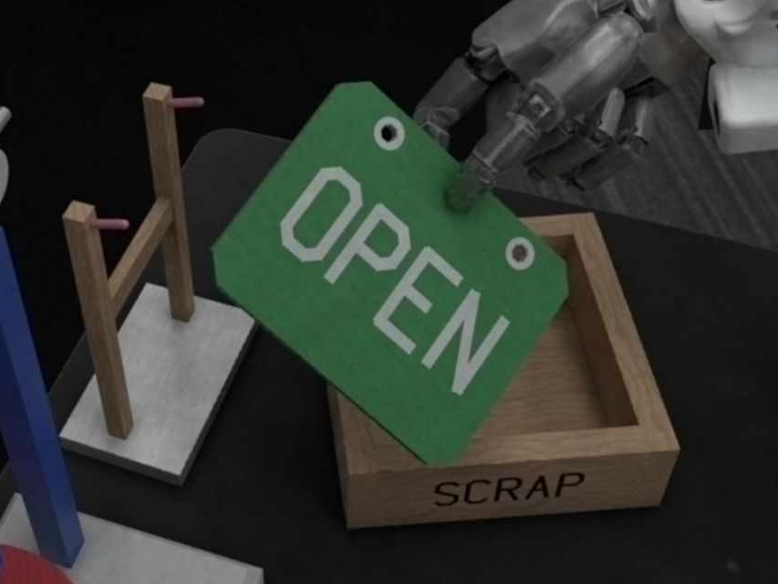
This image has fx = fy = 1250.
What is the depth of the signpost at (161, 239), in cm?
73.9
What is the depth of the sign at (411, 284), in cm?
66.0
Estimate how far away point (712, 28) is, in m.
0.58
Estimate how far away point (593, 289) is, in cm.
74.8
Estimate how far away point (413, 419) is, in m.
0.63
